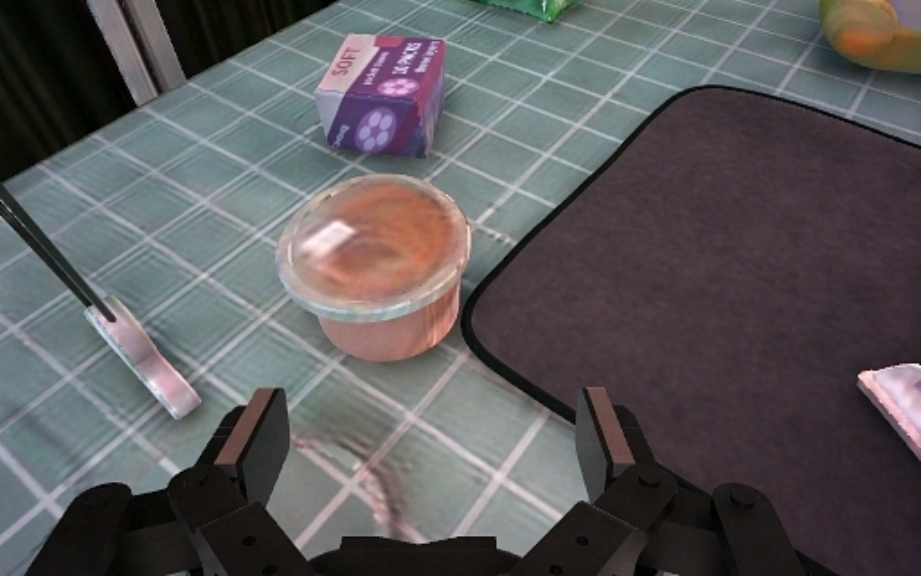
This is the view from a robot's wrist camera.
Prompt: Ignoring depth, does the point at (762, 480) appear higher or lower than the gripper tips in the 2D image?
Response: lower

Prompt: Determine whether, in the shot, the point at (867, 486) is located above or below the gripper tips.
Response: below

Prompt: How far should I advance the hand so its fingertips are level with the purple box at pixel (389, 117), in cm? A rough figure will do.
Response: 22 cm

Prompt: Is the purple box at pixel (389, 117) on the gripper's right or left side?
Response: left

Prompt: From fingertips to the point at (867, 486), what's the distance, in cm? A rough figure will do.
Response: 19 cm

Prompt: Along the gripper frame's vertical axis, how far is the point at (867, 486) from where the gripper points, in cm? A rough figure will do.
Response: down by 6 cm

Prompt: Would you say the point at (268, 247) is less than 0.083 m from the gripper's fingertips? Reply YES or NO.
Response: NO

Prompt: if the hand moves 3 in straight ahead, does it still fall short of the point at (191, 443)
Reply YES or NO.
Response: NO

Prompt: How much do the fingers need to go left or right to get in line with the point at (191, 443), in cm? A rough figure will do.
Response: left by 11 cm

